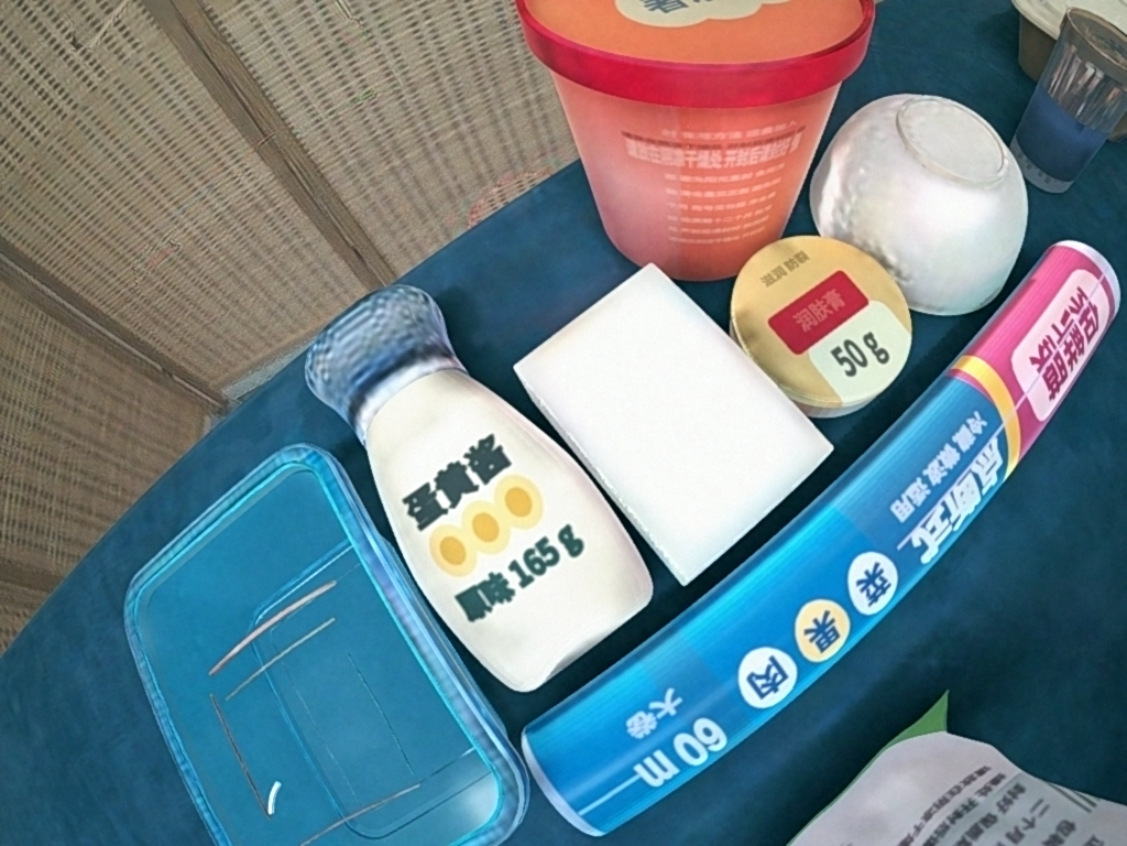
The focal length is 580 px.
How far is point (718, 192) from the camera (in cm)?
17.4
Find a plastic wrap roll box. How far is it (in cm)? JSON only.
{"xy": [784, 583], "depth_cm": 15.2}
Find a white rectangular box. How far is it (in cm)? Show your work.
Position in the image: (649, 350)
Edges: (595, 479), (747, 355)
Span in the image = sqrt((747 - 595)^2 + (479 - 355)^2) = 196 px
True span: about 6.6 cm
Depth = focal length * true span / span in the image = 580 * 6.6 / 196 = 19.5 cm
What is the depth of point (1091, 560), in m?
0.166
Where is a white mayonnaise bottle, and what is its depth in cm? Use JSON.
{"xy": [512, 585], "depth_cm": 16.2}
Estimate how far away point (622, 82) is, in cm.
13.2
